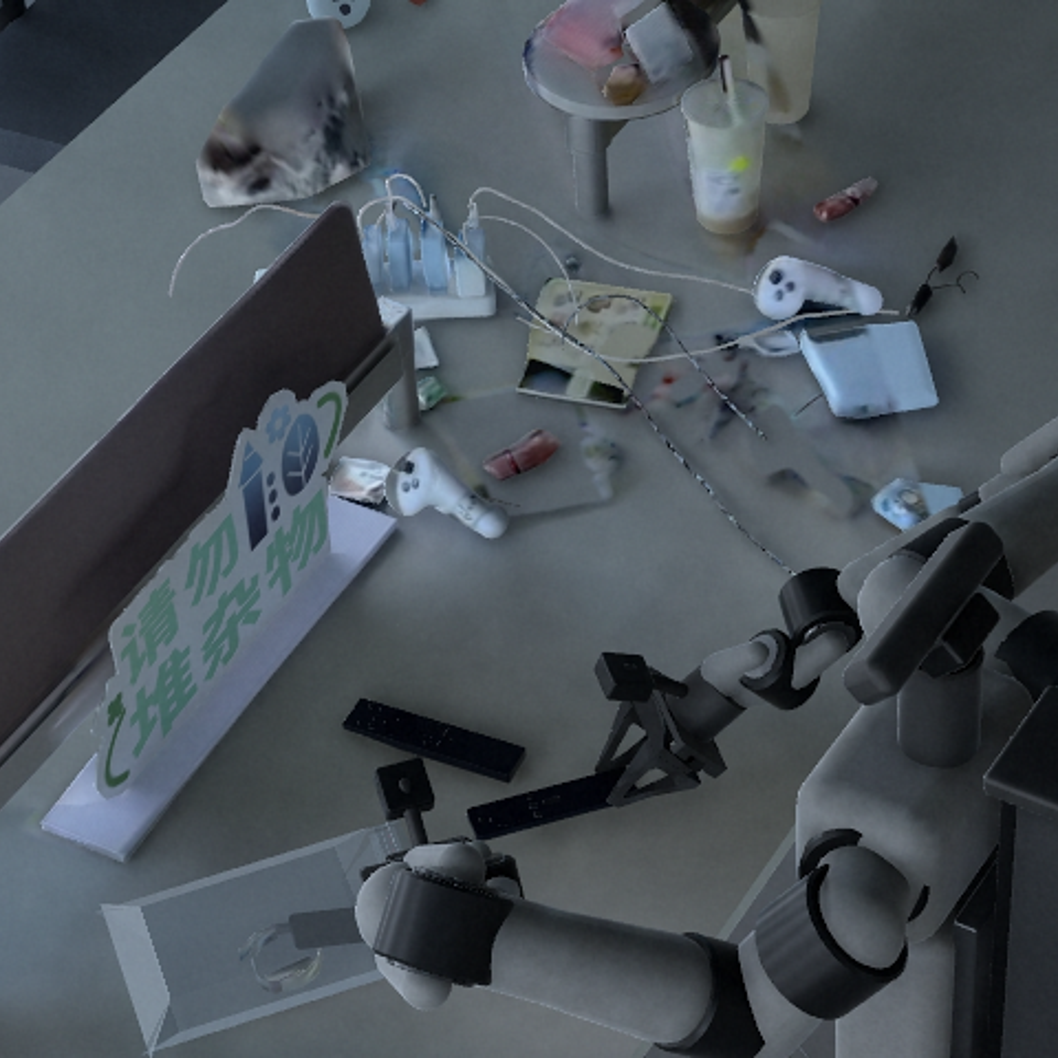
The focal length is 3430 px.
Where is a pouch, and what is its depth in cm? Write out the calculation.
Position in the image: (298, 82)
Opposite edges: (214, 125), (360, 97)
Size in pixels = √((360 − 214)² + (125 − 97)²) = 149 px
Physical size ≈ 17.5 cm
Distance from the camera = focal length × physical size / size in pixels = 3430 × 17.5 / 149 = 402.9 cm
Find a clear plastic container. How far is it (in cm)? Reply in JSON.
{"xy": [188, 933], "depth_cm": 292.5}
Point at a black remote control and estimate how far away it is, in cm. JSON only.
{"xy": [538, 812], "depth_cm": 301.9}
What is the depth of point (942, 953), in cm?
253.0
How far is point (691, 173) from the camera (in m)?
3.675
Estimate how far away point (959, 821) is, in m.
2.472
